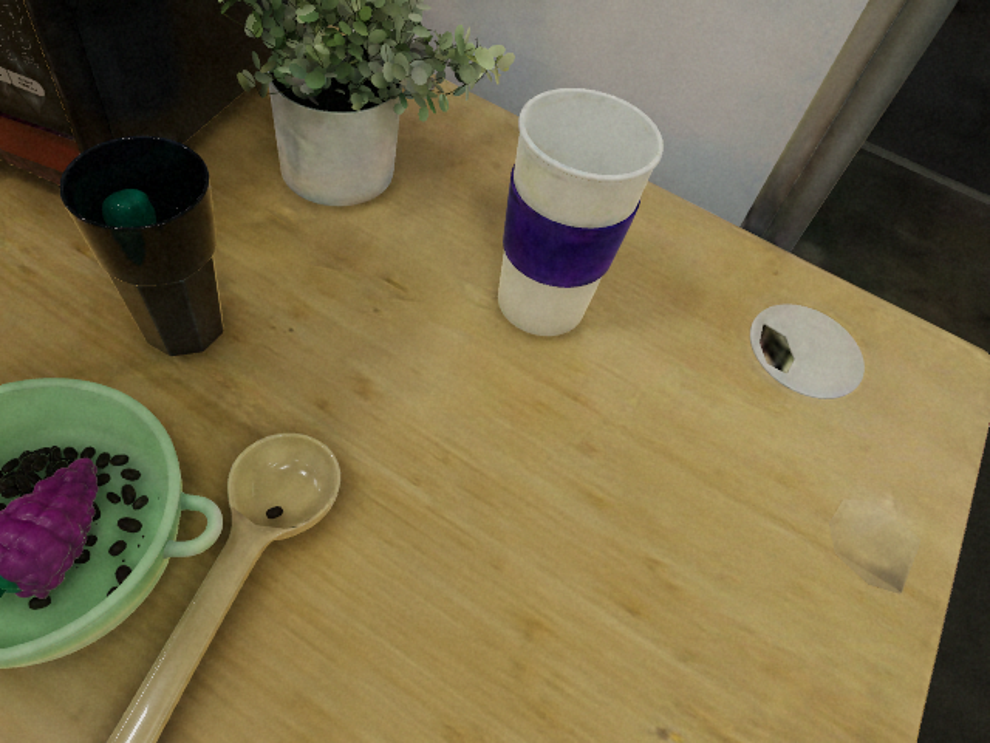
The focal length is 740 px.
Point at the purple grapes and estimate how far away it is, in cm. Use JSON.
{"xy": [34, 559], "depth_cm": 37.0}
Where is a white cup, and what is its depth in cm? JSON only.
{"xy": [549, 293], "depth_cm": 50.5}
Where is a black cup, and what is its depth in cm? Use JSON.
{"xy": [163, 251], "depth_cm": 40.8}
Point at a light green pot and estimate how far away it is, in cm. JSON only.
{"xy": [51, 420], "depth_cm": 43.2}
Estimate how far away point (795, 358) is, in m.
0.57
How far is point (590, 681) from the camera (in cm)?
41.3
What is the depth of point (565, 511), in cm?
47.1
